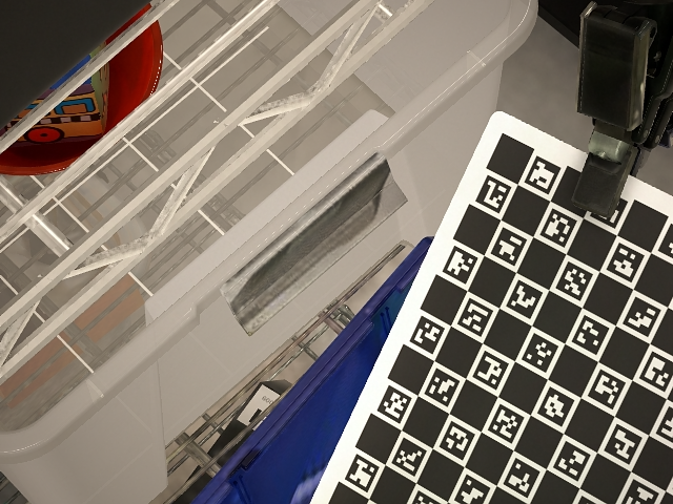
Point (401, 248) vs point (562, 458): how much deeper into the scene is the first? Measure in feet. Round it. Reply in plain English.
By about 1 foot.

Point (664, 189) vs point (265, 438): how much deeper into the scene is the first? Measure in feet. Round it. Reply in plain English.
By about 3 feet.

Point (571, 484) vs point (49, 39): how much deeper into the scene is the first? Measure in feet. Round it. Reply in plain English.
By about 2 feet.

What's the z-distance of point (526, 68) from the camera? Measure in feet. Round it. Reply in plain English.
8 feet, roughly.

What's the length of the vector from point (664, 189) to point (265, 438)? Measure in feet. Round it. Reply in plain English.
roughly 3 feet

